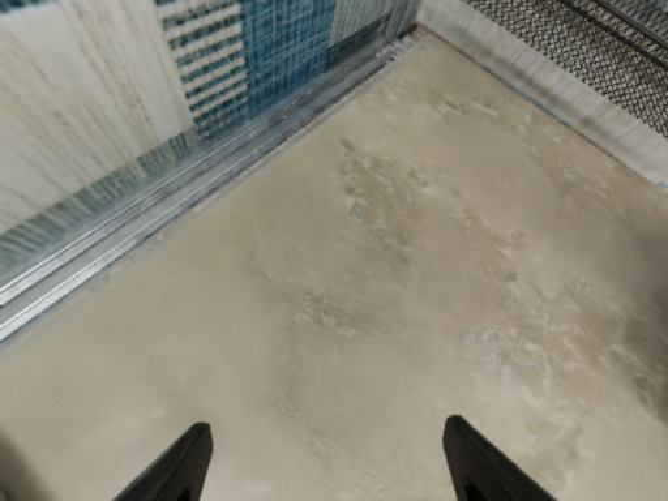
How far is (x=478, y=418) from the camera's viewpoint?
19.3 cm

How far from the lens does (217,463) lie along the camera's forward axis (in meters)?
0.155

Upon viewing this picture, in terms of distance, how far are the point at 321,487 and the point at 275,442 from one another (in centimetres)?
3.8

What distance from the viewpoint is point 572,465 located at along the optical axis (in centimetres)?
19.4

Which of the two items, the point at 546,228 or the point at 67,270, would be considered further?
the point at 546,228

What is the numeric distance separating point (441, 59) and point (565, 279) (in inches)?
12.54

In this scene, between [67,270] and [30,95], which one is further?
[67,270]

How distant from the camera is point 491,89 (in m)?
0.357

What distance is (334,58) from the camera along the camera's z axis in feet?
1.210

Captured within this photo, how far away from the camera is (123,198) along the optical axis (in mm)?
238

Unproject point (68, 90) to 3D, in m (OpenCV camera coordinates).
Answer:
(-0.165, -0.099, 0.163)

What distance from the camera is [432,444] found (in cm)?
18.1

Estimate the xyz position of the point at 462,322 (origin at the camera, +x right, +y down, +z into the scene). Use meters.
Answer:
(0.107, 0.060, 0.219)

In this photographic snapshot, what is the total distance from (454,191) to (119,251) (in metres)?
0.307

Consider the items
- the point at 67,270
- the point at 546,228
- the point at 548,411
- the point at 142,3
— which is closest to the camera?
the point at 142,3

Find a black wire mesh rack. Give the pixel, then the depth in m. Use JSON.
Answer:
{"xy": [656, 38], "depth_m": 0.205}

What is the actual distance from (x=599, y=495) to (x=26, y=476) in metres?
0.362

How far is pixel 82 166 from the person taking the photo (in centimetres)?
19.9
